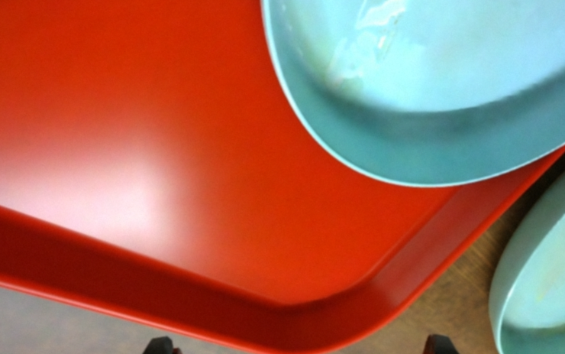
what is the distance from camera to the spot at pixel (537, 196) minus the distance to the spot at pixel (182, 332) 7.9 centimetres.
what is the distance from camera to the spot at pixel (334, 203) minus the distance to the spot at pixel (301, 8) 6.4 centimetres.
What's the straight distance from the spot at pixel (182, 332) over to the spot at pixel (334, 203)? 7.4 centimetres.
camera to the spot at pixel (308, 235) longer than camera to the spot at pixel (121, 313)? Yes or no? Yes.
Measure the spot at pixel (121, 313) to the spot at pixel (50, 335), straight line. 3.7 centimetres.
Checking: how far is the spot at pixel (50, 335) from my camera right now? 25.5 centimetres.
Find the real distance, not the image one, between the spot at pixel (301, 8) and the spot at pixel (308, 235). 9.9 centimetres.
